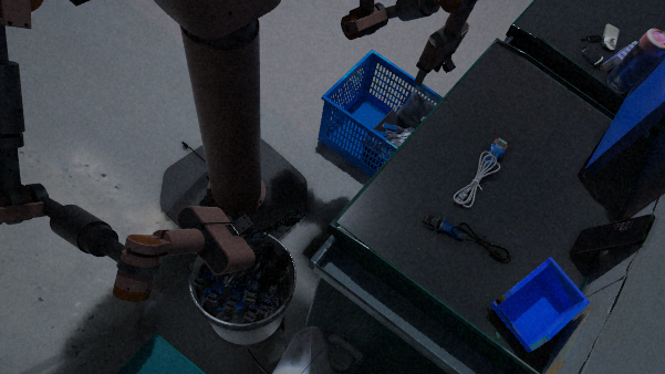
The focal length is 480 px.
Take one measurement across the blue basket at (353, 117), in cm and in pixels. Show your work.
Actual size ≈ 43.1 cm
Edge pixels: (333, 151), (404, 72)
Size in pixels = √((404 - 333)² + (151 - 72)²) = 106 px
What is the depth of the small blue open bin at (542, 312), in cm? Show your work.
Actual size ≈ 14.8 cm
Edge pixels: (510, 329), (571, 280)
Size in pixels = √((571 - 510)² + (329 - 280)²) = 78 px
Distance from the camera = focal length × actual size / size in pixels = 480 × 14.8 / 78 = 91.1 cm
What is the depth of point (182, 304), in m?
1.61
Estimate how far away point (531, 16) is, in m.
1.29
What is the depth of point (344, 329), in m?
1.30
